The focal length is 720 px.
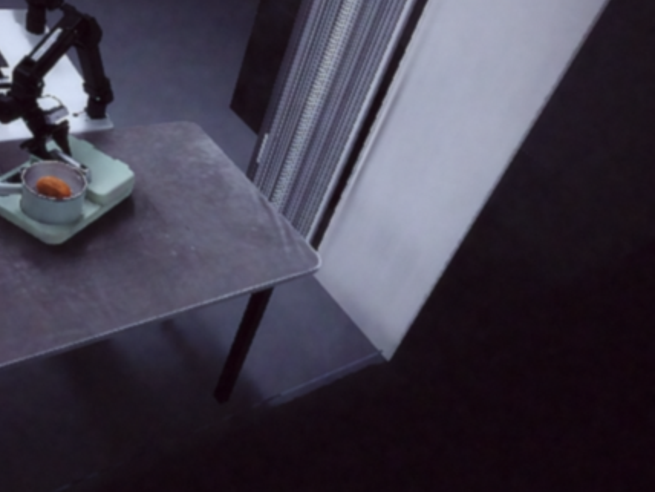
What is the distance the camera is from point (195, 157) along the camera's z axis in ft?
7.666

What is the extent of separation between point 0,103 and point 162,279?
1.970 feet

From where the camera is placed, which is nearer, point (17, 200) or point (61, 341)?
point (61, 341)

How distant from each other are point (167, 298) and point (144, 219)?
306mm

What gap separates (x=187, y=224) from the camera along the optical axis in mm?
2071

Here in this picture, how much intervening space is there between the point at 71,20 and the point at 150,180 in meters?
0.502

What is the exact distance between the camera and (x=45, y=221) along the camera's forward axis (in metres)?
1.789

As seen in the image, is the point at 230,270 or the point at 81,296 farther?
the point at 230,270

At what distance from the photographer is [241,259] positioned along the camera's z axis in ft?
6.678

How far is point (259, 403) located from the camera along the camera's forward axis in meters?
2.523

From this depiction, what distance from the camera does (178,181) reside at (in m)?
2.209

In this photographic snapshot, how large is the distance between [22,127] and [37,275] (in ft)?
2.051

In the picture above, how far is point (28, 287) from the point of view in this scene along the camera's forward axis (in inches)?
66.74

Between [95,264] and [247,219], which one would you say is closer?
[95,264]

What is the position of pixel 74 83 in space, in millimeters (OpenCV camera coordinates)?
(-858, -545, 2393)

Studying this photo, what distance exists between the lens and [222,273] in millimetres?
1967

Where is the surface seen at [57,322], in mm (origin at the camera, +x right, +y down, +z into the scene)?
(-639, 180, 1647)
